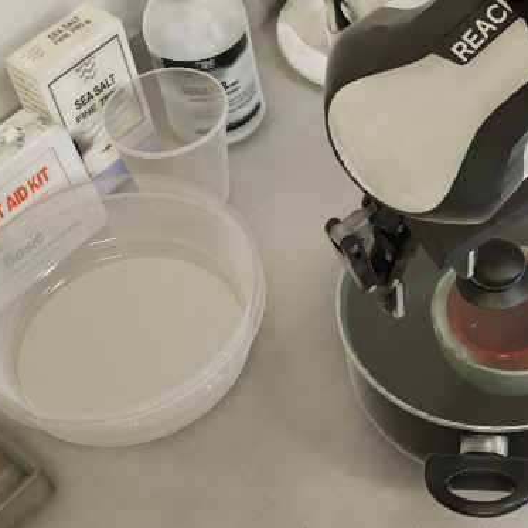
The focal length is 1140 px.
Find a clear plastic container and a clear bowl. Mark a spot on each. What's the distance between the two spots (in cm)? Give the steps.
Clear plastic container: at (145, 113), depth ~ 109.4 cm
Clear bowl: at (70, 297), depth ~ 103.2 cm
Difference in the image plane ~ 18.8 cm
Depth difference = 109.4 - 103.2 = 6.2 cm
Total distance = sqrt(difference in the image plane**2 + depth difference**2) = sqrt(18.8**2 + 6.2**2) = 19.8 cm
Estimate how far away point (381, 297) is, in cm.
76.0
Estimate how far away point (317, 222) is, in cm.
109.1
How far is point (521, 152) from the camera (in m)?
0.461
